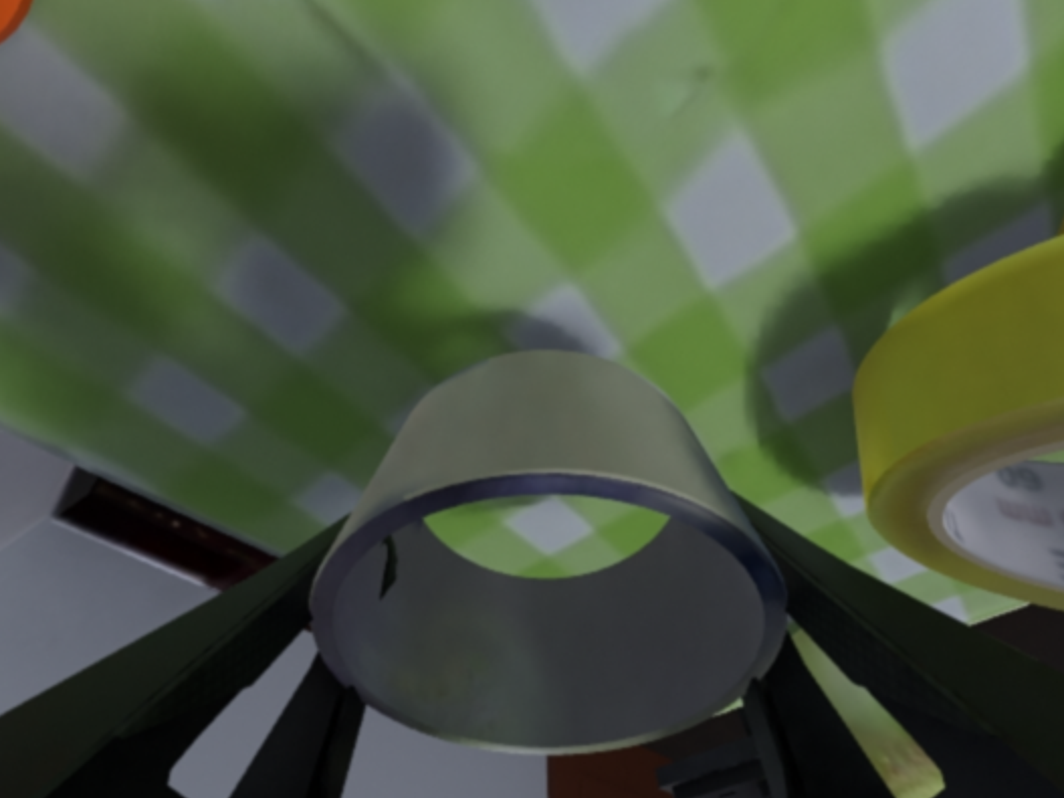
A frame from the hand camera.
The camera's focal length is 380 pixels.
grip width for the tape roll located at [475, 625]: 8 cm
